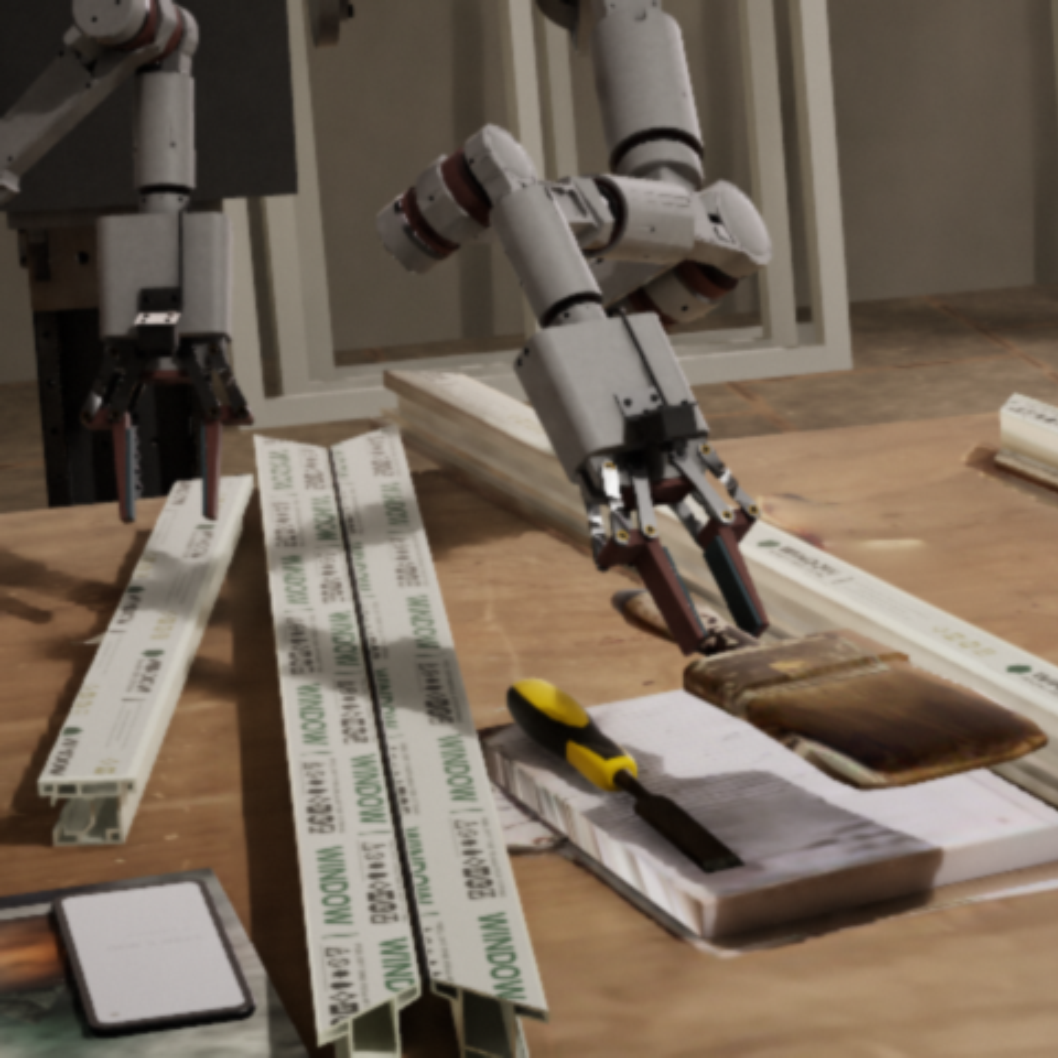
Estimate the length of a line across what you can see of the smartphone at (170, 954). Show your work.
Physical span ≈ 8.3 cm
Opposite edges: (70, 968), (233, 946)
Span in pixels = sqrt((233 - 70)^2 + (968 - 946)^2) = 164 px
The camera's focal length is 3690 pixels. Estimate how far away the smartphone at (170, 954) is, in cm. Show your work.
Distance from the camera = focal length * physical span / span in pixels = 3690 * 8.3 / 164 = 186.8 cm
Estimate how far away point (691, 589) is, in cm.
247.1
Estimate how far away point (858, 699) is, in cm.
193.7
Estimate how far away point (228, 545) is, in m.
2.50
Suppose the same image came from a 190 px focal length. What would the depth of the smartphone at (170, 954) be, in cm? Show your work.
Distance from the camera = focal length * physical span / span in pixels = 190 * 8.3 / 164 = 9.6 cm
